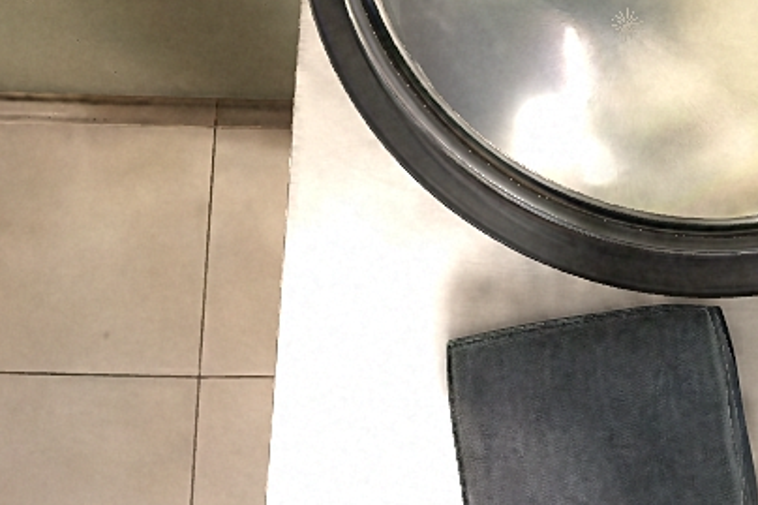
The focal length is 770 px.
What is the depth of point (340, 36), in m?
0.297
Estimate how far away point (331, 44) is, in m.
0.297
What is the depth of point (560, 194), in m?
0.286
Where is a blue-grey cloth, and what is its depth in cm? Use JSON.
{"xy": [659, 460], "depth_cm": 37.9}
